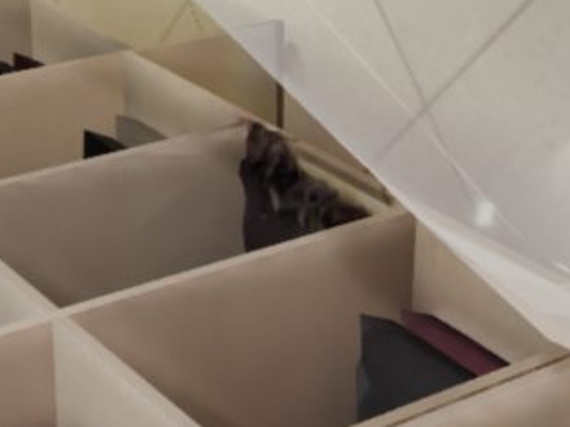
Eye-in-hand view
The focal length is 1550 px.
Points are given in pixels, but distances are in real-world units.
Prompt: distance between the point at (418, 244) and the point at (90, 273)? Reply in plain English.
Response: Somewhere around 0.40 metres.

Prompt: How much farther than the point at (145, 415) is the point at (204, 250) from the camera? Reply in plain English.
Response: 0.58 metres behind.

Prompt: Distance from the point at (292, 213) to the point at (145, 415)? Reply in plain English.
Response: I get 0.50 metres.

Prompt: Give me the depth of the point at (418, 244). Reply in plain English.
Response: Its depth is about 1.58 metres.

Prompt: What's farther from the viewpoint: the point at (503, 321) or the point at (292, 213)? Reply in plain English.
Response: Probably the point at (292, 213).

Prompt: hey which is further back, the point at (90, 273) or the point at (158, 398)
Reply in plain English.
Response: The point at (90, 273) sits farther back.

